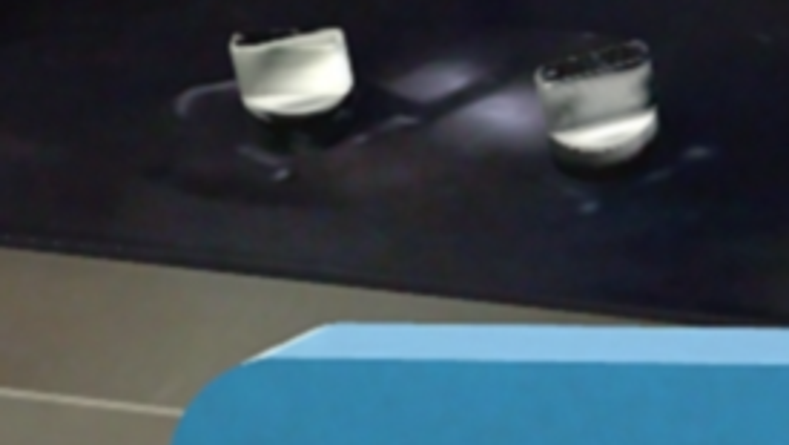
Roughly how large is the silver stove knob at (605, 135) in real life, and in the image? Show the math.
Actual size ~ 4.1 cm
Edge pixels: (589, 55), (614, 180)
Size in pixels = sqrt((614 - 589)**2 + (180 - 55)**2) = 127 px
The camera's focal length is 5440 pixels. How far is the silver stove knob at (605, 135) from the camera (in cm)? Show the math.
Distance = focal length * actual size / size in pixels = 5440 * 4.1 / 127 = 175.6 cm
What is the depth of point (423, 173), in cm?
176.6
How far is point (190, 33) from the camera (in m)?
1.842
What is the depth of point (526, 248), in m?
1.730
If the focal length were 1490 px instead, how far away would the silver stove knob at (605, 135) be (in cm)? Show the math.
Distance = focal length * actual size / size in pixels = 1490 * 4.1 / 127 = 48.1 cm
